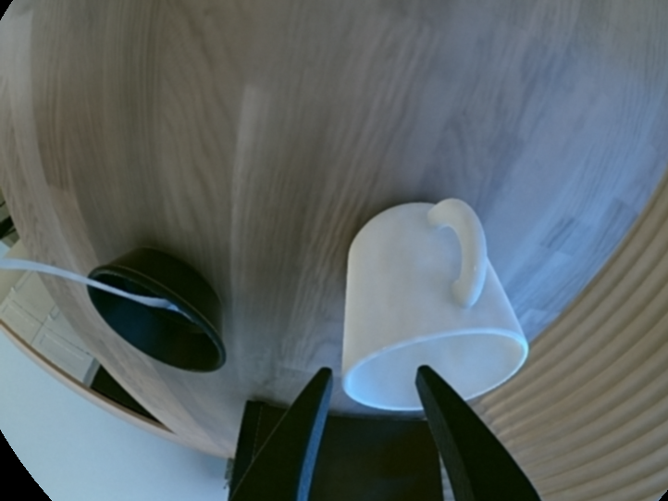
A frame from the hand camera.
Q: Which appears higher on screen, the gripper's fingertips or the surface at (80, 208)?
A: the surface at (80, 208)
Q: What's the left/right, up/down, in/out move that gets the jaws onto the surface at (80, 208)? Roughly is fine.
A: left by 23 cm; up by 6 cm; forward by 6 cm
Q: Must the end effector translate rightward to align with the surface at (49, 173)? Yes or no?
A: no
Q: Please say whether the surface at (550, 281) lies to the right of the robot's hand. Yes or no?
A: yes
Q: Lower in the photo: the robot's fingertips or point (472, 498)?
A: point (472, 498)
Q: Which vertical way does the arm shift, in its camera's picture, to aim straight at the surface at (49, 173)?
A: up
